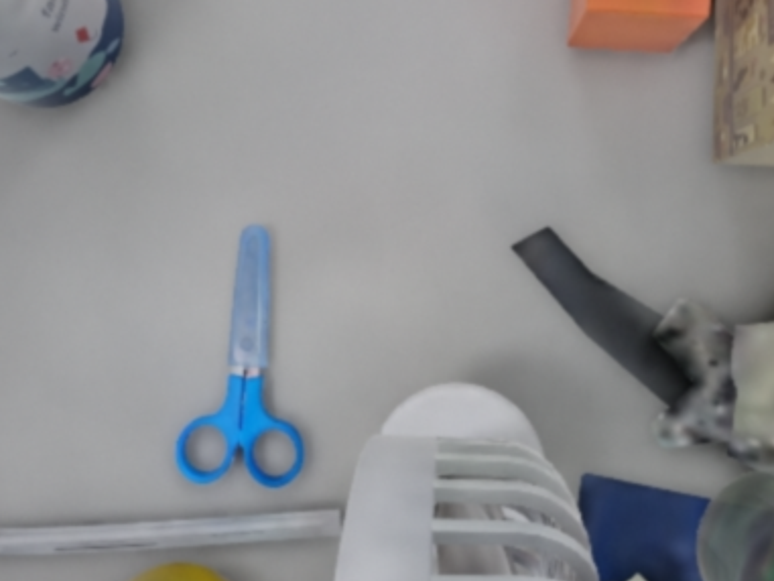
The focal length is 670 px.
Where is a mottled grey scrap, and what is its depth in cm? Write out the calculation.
Position in the image: (701, 348)
Endpoints: (691, 444), (697, 304)
Span in the image = √((697 - 691)² + (444 - 304)²) = 140 px
Actual span ≈ 6.6 cm
Distance from the camera = focal length × actual span / span in the image = 670 × 6.6 / 140 = 31.6 cm
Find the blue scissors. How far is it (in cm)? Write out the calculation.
Position in the image: (232, 417)
Endpoints: (210, 414), (294, 479)
Span in the image = √((294 - 210)² + (479 - 414)²) = 106 px
Actual span ≈ 5.1 cm
Distance from the camera = focal length × actual span / span in the image = 670 × 5.1 / 106 = 32.2 cm
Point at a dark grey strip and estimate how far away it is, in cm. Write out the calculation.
Position in the image: (614, 334)
Endpoints: (524, 239), (692, 384)
Span in the image = √((692 - 524)² + (384 - 239)²) = 222 px
Actual span ≈ 10.7 cm
Distance from the camera = focal length × actual span / span in the image = 670 × 10.7 / 222 = 32.3 cm
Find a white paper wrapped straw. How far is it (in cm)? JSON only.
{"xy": [5, 541], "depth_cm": 31.7}
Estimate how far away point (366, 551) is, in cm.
9.0
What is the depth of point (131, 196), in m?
0.327
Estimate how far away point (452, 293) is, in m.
0.324
